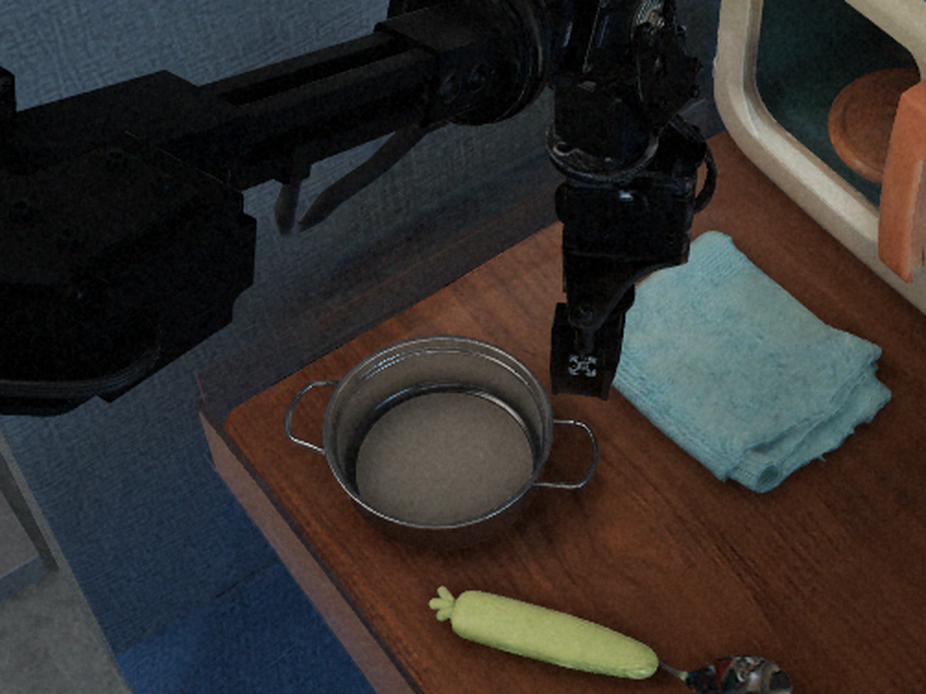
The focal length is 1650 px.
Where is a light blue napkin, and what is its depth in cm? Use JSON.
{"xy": [805, 382], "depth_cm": 74.2}
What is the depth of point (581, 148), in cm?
58.6
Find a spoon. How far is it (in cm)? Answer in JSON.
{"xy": [744, 687], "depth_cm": 65.6}
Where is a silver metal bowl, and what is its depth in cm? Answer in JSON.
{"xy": [480, 443], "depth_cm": 73.7}
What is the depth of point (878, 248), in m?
0.756
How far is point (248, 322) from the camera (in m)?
0.831
